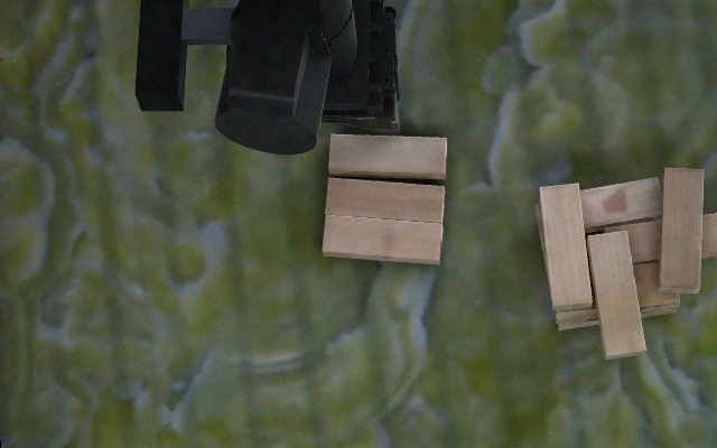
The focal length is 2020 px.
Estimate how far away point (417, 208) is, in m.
1.281
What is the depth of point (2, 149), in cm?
132.5
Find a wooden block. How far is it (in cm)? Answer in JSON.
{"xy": [674, 218], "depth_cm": 122.3}
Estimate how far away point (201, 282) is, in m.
1.296
